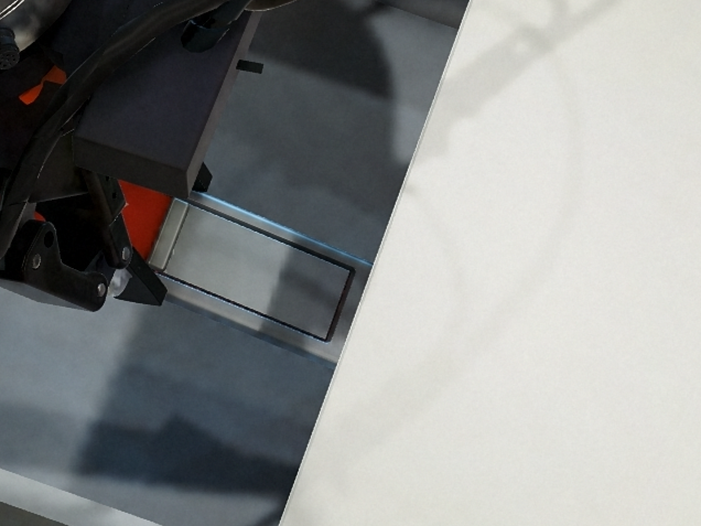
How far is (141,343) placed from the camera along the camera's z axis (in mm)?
1090

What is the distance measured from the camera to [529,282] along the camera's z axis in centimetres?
94.0

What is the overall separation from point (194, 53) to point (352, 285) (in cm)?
22.0

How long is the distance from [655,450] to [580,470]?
0.094 ft

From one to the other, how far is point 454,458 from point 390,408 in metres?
0.029

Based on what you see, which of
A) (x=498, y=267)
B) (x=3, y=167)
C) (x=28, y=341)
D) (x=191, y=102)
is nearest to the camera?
(x=191, y=102)

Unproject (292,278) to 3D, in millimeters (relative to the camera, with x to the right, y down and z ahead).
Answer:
(-23, 6, 1000)

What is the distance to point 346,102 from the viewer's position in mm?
1136

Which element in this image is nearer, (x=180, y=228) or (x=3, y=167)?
(x=3, y=167)

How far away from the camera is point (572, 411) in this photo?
0.924 meters

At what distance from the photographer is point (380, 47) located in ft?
3.763

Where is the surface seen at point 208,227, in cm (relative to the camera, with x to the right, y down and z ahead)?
(-5.5, -1.4, 99.7)

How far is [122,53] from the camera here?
0.789m

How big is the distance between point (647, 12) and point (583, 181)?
7.6cm

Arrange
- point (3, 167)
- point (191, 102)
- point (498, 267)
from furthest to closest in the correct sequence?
point (498, 267) → point (3, 167) → point (191, 102)

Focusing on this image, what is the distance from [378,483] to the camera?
2.981 feet

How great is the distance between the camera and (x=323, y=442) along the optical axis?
912mm

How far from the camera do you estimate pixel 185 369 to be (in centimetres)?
108.7

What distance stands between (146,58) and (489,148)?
195mm

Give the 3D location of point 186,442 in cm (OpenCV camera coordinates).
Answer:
(-6.9, 7.5, 107.6)

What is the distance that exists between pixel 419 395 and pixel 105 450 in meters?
0.200

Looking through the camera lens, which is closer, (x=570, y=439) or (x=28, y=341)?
(x=570, y=439)

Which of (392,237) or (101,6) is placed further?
(392,237)
